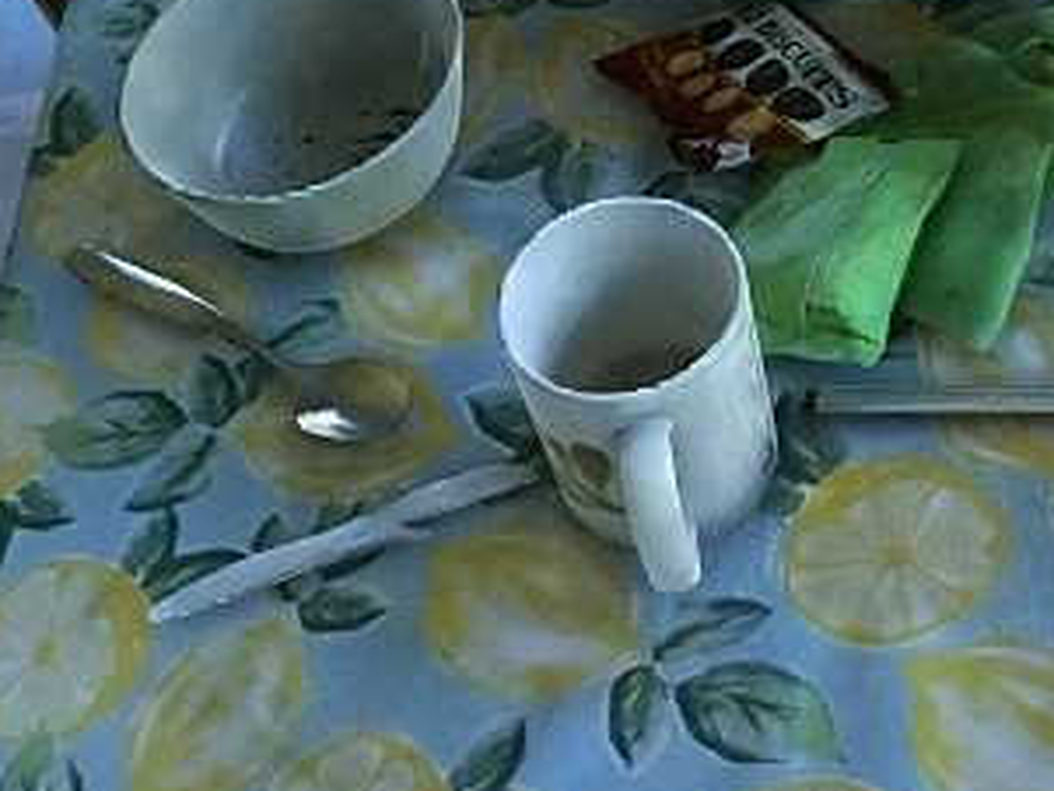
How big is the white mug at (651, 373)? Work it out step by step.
True size ≈ 12.7 cm
Edges: (580, 206), (720, 535)
Size in pixels = √((720 − 580)² + (535 − 206)²) = 358 px
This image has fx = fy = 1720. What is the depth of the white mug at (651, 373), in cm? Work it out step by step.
Distance from the camera = focal length × true size ÷ size in pixels = 1720 × 12.7 ÷ 358 = 61.0 cm
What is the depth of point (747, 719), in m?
0.578
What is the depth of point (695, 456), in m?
0.573
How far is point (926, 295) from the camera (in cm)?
63.8
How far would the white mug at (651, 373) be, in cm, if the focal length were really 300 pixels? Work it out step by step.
Distance from the camera = focal length × true size ÷ size in pixels = 300 × 12.7 ÷ 358 = 10.6 cm
